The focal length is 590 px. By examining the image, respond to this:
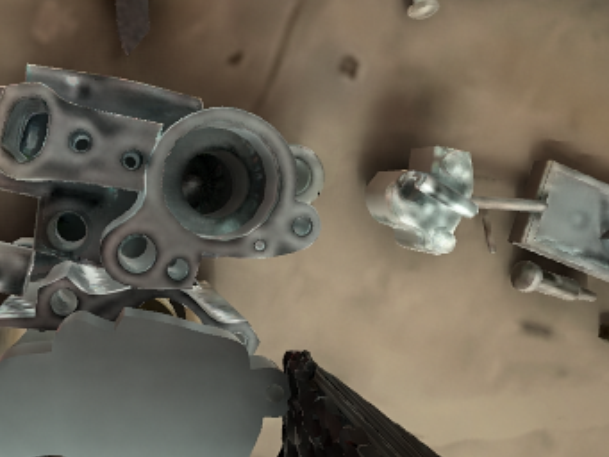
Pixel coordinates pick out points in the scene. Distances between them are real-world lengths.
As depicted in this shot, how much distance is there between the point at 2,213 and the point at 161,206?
67 mm

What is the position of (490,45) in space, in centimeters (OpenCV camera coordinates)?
(4.6, -5.1, 18.0)

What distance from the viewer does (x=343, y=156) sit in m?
0.168

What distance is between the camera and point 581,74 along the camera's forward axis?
7.46 inches

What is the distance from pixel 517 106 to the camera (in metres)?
0.184

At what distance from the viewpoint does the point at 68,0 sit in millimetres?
140

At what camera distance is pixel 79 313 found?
0.090 metres

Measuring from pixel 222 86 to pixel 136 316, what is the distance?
8.5 centimetres

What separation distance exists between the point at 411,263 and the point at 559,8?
0.268ft

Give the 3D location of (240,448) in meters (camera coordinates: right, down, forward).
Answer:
(-0.012, 0.034, 0.094)

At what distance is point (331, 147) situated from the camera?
0.548 feet

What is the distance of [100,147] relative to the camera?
0.097m

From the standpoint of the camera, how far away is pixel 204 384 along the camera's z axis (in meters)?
0.092

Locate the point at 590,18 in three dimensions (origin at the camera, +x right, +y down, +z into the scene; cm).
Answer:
(7.2, -5.9, 18.9)

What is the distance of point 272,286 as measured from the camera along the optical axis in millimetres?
164
